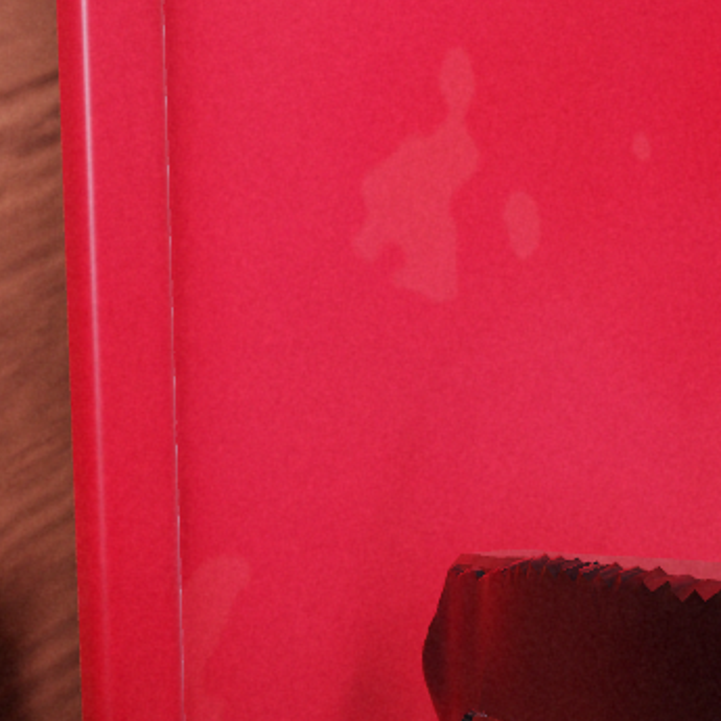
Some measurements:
**How far ahead, along the approach direction, is the surface at (224, 243) from the gripper fingers (millimeters)?**
39 mm.

**Along the hand's up/down axis, how far is the surface at (224, 243) from the gripper's pointing line (millimeters)?**
21 mm up.

**Is the fingertip distance to the surface at (498, 331) shorter than 100 mm? Return a boolean.**
True

**Report the horizontal and vertical correction that brings the gripper in line with the surface at (266, 423). Give it in millimeters.**
6 mm right / 3 mm up.

**What's the remaining forward stroke to the surface at (266, 423) (millimeters)?**
41 mm.

